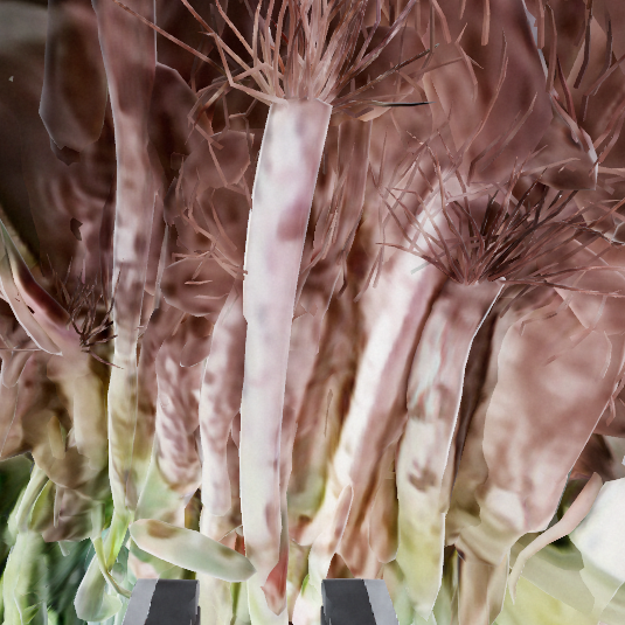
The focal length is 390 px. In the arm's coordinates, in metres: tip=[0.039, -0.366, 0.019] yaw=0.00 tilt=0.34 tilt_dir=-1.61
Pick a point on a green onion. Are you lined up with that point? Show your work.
Green onion: at (271, 231)
Going straight down, the gripper lands at: (262, 388)
Error right in the image ≈ 0.002 m
Error up in the image ≈ 0.067 m
Image right, in the arm's axes = (cos(yaw), sin(yaw)) = (cos(0.00), sin(0.00)) = (1.000, 0.000)
Image up, in the arm's axes = (-sin(yaw), cos(yaw)) = (0.000, 1.000)
Move = error right * image right + error up * image up = 0.002 * (1.000, 0.000) + 0.067 * (0.000, 1.000) = (0.002, 0.067) m
Target = tip + move = (0.039, -0.366) + (0.002, 0.067) = (0.041, -0.299) m
Length of the move = sqrt(0.002^2 + 0.067^2) = 0.067 m
Lined up (within 0.02 m)? 0.067 >= 0.02, so no
